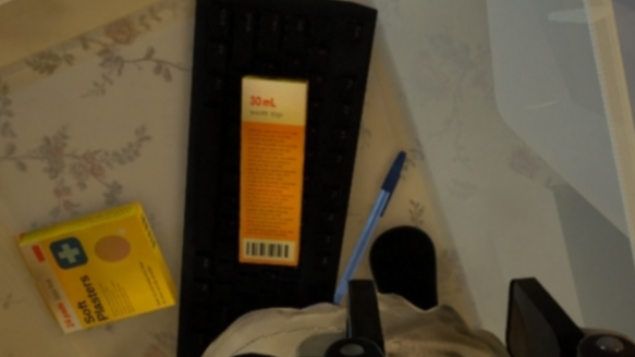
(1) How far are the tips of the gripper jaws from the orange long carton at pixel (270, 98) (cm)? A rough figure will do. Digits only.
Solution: 27
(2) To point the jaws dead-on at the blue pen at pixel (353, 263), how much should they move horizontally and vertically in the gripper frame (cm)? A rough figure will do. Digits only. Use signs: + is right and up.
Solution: -1, -12
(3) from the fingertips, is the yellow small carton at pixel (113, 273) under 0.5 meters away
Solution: Yep.
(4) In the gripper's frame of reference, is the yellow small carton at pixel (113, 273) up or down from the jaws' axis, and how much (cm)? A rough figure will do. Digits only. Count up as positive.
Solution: -10
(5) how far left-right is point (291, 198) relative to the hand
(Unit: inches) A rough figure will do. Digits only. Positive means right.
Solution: -2
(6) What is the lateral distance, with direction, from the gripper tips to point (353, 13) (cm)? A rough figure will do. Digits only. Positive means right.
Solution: -1
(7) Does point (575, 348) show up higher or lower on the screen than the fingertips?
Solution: Lower.
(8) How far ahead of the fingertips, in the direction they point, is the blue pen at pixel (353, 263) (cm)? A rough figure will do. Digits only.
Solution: 34
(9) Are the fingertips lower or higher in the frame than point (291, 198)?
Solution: Lower.
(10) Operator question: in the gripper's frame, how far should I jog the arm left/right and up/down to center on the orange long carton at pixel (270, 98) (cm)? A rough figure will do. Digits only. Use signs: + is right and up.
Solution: -7, 3
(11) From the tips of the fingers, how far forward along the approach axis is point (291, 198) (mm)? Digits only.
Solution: 266
